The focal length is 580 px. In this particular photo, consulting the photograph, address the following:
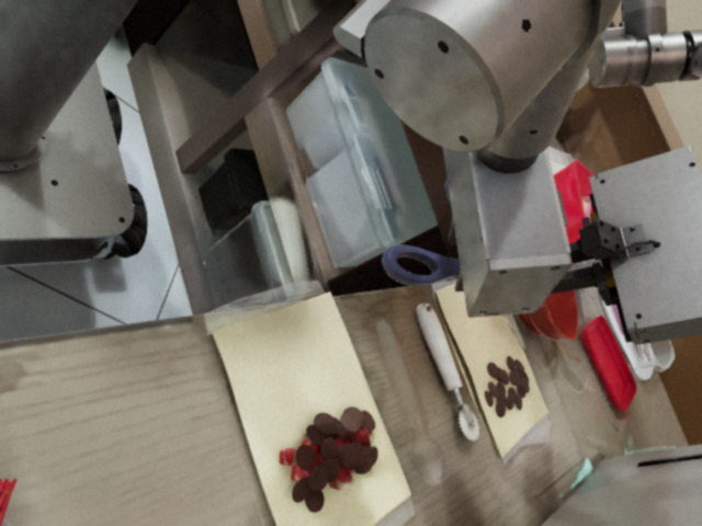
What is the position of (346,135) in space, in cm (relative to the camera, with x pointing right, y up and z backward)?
(-1.0, 26.6, -120.0)

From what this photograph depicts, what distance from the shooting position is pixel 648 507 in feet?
2.226

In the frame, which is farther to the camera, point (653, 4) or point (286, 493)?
point (653, 4)

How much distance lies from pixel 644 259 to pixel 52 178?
104.6 cm

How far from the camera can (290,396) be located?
0.541 meters

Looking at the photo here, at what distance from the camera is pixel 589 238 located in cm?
46.8

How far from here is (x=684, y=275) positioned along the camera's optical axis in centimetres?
44.6

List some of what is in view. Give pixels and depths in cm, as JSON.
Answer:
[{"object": "brown chocolate chips", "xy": [353, 421], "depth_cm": 56.7}, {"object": "blue handled scissors", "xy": [403, 276], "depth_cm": 45.7}, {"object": "pale yellow sheet", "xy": [473, 344], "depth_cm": 79.3}, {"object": "white pastry wheel cutter", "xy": [452, 380], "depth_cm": 69.9}, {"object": "red container lid", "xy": [603, 347], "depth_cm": 111.4}]

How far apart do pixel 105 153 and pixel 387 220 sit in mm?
607

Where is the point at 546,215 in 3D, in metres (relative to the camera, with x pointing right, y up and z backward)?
(0.104, 0.025, -0.307)

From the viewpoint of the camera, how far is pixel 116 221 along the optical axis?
1.169m

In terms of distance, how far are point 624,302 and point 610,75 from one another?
14.31 inches

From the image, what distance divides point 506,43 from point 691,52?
0.672 meters

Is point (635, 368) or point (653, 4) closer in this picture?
point (653, 4)

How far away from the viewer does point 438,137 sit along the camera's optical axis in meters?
0.195

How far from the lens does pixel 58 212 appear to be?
109.1 cm

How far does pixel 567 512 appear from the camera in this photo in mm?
753

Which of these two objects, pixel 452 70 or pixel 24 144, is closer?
pixel 452 70
